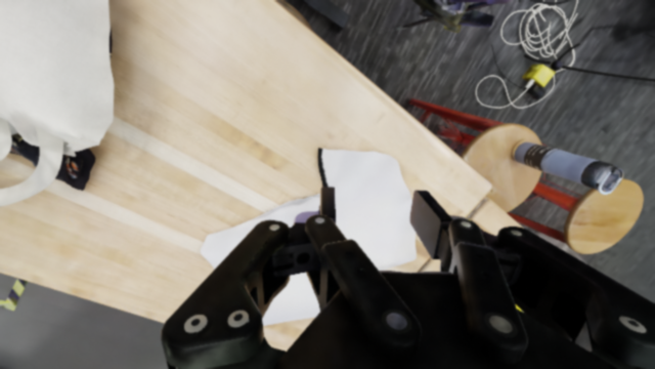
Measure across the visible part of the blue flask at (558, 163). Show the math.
True size ≈ 20.6 cm
Edges: (514, 151), (583, 170)
Apparent size = sqrt((583 - 514)^2 + (170 - 151)^2) = 72 px
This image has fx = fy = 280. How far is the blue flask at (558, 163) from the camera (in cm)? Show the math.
Distance = focal length * true size / apparent size = 280 * 20.6 / 72 = 80.1 cm
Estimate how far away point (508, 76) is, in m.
1.557
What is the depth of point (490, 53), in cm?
149.3
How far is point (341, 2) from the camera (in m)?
1.282
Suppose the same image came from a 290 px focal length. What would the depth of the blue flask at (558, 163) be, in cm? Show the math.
Distance = focal length * true size / apparent size = 290 * 20.6 / 72 = 83.0 cm
